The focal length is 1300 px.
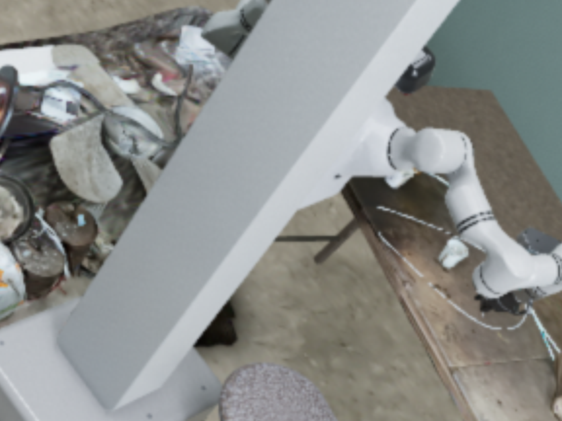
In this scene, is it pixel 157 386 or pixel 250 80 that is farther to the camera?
pixel 157 386

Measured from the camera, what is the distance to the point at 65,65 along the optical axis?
3515mm

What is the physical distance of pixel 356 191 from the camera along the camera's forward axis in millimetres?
2928

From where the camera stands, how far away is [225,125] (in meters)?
2.440

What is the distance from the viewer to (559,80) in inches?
156.11

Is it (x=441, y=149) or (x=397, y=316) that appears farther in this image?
(x=397, y=316)

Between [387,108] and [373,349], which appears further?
[373,349]

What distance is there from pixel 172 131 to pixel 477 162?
2.729 ft

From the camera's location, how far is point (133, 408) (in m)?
2.943

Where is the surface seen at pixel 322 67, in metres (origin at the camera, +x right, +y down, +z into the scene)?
(0.071, -0.246, 2.261)

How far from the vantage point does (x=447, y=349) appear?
2730 millimetres

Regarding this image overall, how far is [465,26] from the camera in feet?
13.995

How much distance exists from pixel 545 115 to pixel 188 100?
3.702ft

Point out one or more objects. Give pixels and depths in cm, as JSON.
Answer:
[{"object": "dark brown short cylinder", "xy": [73, 230], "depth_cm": 340.7}, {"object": "light grey curved slab", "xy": [77, 164], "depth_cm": 332.5}]

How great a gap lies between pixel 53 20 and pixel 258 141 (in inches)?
74.18

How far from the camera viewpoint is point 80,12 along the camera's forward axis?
4175 mm

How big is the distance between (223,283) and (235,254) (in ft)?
0.419

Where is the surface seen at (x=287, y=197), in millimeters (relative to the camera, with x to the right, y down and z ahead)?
(12, -24, 2477)
